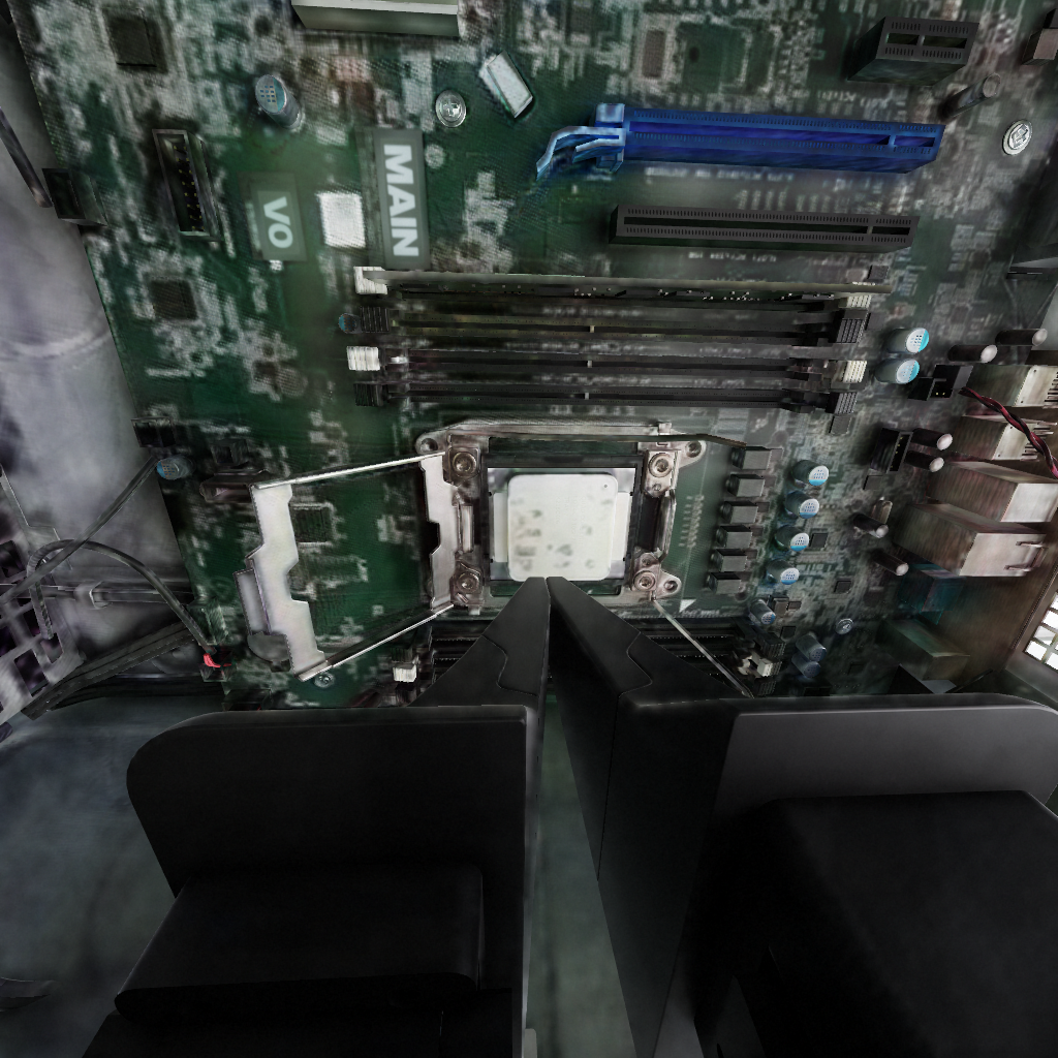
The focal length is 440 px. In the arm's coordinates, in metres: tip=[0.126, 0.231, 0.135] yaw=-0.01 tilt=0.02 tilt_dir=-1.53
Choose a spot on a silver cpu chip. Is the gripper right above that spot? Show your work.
Silver cpu chip: pixel (562, 522)
Spot straight below the gripper: (531, 517)
Offset right in the picture ≈ 0.012 m
Offset up in the picture ≈ -0.002 m
Picture right, in the arm's axes = (cos(yaw), sin(yaw)) = (cos(-0.01), sin(-0.01)) = (1.000, -0.010)
Picture up, in the arm's axes = (-sin(yaw), cos(yaw)) = (0.010, 1.000)
Move = offset right × picture right + offset up × picture up = 0.012 × (1.000, -0.010) + (-0.002) × (0.010, 1.000) = (0.012, -0.002) m
Goal = tip + move = (0.126, 0.231) + (0.012, -0.002) = (0.138, 0.229) m
Length of the move = √(0.012² + (-0.002)²) = 0.012 m
Lined up (within 0.02 m)? 0.012 < 0.02, so yes
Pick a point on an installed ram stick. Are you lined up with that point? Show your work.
Installed ram stick: pixel (536, 283)
Spot straight below the gripper: (531, 517)
Offset right in the picture ≈ -0.001 m
Offset up in the picture ≈ 0.071 m
Picture right, in the arm's axes = (cos(yaw), sin(yaw)) = (cos(-0.01), sin(-0.01)) = (1.000, -0.010)
Picture up, in the arm's axes = (-sin(yaw), cos(yaw)) = (0.010, 1.000)
Move = offset right × picture right + offset up × picture up = -0.001 × (1.000, -0.010) + 0.071 × (0.010, 1.000) = (0.000, 0.071) m
Goal = tip + move = (0.126, 0.231) + (0.000, 0.071) = (0.126, 0.302) m
Length of the move = √(0.000² + 0.071²) = 0.071 m
Lined up (within 0.02 m)? 0.071 ≥ 0.02, so no
